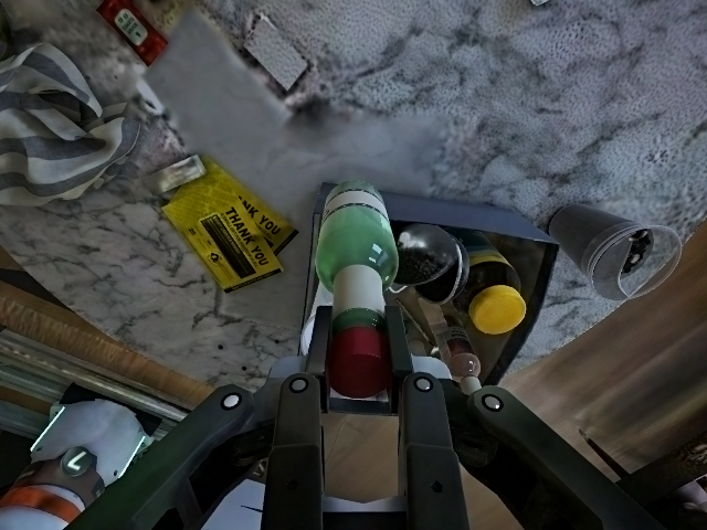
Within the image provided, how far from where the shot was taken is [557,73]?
1.241 feet

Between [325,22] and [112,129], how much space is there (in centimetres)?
26.3

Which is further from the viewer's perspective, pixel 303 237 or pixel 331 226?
pixel 303 237

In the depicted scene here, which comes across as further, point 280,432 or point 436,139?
point 436,139

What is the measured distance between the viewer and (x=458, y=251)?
315 millimetres

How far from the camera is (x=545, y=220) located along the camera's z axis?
0.468 metres

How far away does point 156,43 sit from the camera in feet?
1.159

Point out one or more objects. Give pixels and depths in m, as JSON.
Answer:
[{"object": "yellow thank you card", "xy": [266, 221], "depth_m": 0.459}, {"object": "yellow rectangular packaging", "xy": [230, 230], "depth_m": 0.463}, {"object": "striped cloth", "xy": [34, 97], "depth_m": 0.330}, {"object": "green bottle", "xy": [349, 245], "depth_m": 0.171}, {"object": "cup", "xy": [649, 275], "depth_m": 0.390}, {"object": "small red packet", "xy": [132, 23], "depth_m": 0.342}]

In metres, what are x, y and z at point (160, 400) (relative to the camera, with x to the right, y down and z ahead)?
(-0.384, 0.269, 0.659)

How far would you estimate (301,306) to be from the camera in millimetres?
534

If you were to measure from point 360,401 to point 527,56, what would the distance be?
497 millimetres

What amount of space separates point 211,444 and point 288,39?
0.400 m

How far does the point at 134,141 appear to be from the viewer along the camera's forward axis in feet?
1.296

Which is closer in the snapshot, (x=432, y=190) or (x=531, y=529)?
(x=531, y=529)

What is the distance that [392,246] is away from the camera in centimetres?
18.1

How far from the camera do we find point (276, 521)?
0.210ft

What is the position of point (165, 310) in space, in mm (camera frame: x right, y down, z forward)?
(-304, 74, 533)

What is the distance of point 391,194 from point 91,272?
0.458 metres
